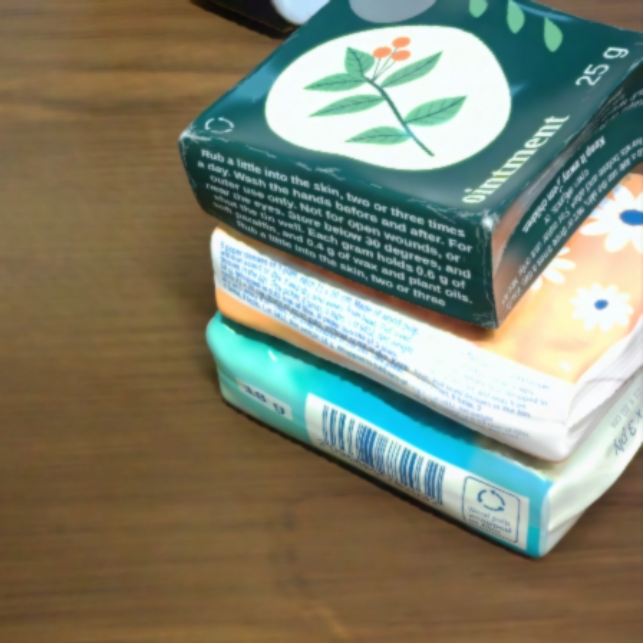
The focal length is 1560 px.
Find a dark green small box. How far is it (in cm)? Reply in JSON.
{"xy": [503, 148], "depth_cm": 24.7}
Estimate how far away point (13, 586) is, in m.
0.276
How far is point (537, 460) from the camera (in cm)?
26.1
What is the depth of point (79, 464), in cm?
29.8
